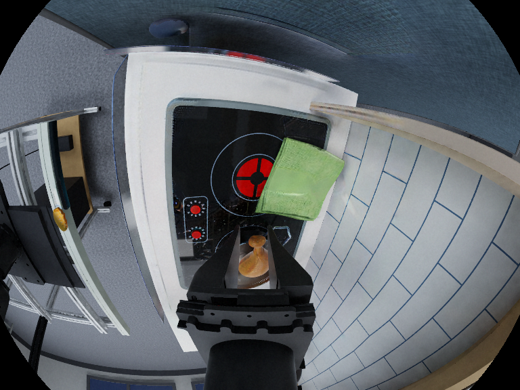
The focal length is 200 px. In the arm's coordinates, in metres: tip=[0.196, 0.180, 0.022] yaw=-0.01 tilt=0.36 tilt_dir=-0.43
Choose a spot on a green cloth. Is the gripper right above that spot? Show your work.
Green cloth: pixel (288, 179)
Where the gripper would land: (237, 198)
Error right in the picture ≈ 0.062 m
Error up in the picture ≈ 0.020 m
Picture right, in the arm's axes = (cos(yaw), sin(yaw)) = (cos(-0.01), sin(-0.01)) = (1.000, -0.010)
Picture up, in the arm's axes = (-sin(yaw), cos(yaw)) = (0.010, 1.000)
Move = error right · picture right + error up · picture up = 0.062 · (1.000, -0.010) + 0.020 · (0.010, 1.000) = (0.062, 0.019) m
Goal = tip + move = (0.196, 0.180) + (0.062, 0.019) = (0.258, 0.199) m
Length of the move = √(0.062² + 0.019²) = 0.065 m
Lined up (within 0.02 m)? 0.065 ≥ 0.02, so no
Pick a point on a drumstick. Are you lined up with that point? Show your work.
Drumstick: pixel (247, 264)
Where the gripper would land: (237, 198)
Error right in the picture ≈ 0.000 m
Error up in the picture ≈ -0.083 m
Picture right, in the arm's axes = (cos(yaw), sin(yaw)) = (cos(-0.01), sin(-0.01)) = (1.000, -0.010)
Picture up, in the arm's axes = (-sin(yaw), cos(yaw)) = (0.010, 1.000)
Move = error right · picture right + error up · picture up = 0.000 · (1.000, -0.010) + (-0.083) · (0.010, 1.000) = (-0.001, -0.083) m
Goal = tip + move = (0.196, 0.180) + (-0.001, -0.083) = (0.195, 0.097) m
Length of the move = √((-0.001)² + (-0.083)²) = 0.083 m
Lined up (within 0.02 m)? 0.083 ≥ 0.02, so no
